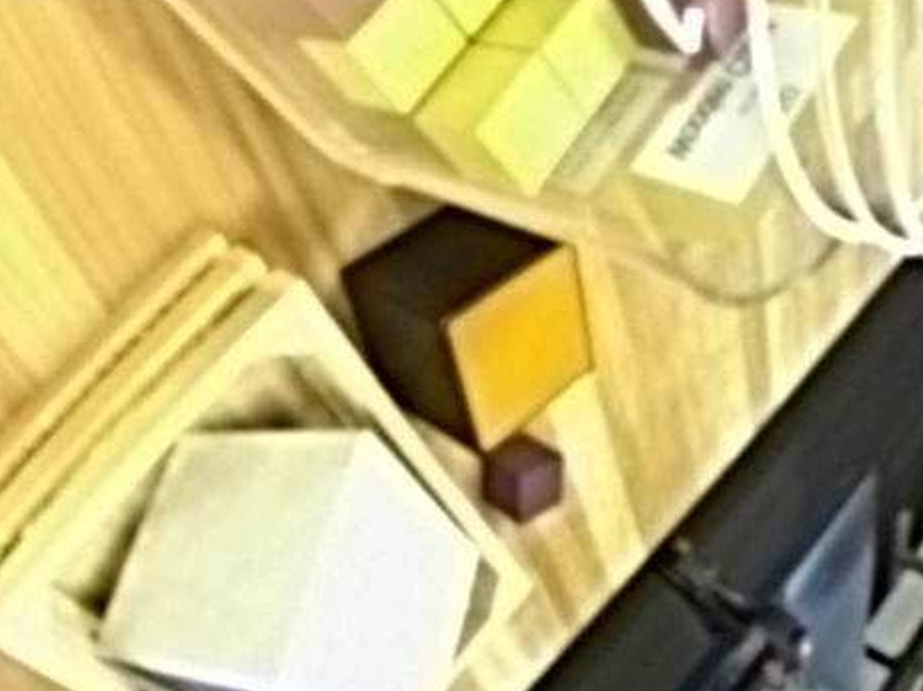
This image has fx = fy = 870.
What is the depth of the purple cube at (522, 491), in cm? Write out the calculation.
Actual span ≈ 4.1 cm
Edges: (522, 430), (522, 526)
Span in pixels = 526 - 430 = 96 px
Distance = focal length * actual span / span in pixels = 870 * 4.1 / 96 = 37.2 cm
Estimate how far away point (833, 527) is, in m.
0.653
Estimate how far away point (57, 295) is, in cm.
19.7
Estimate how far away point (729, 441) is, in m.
0.521
